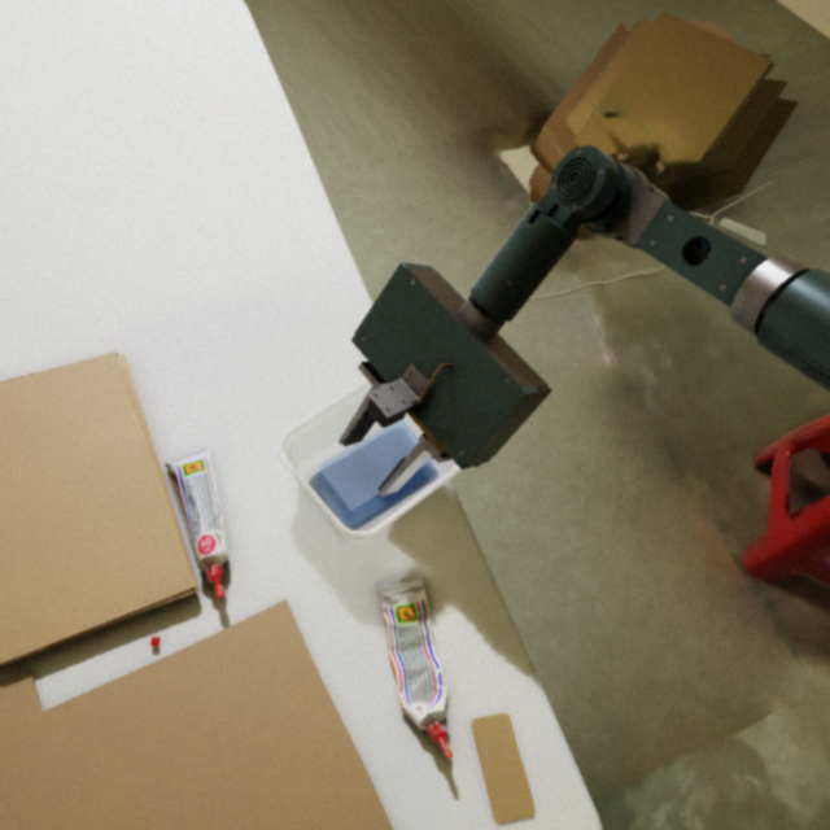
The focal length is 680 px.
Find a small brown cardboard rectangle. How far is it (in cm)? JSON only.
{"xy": [494, 756], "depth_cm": 51.4}
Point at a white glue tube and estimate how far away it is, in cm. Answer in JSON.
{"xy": [409, 597], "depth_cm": 56.5}
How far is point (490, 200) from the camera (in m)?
2.029
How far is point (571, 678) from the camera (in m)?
1.305
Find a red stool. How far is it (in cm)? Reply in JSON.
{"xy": [808, 549], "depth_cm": 134.1}
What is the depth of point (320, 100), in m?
2.180
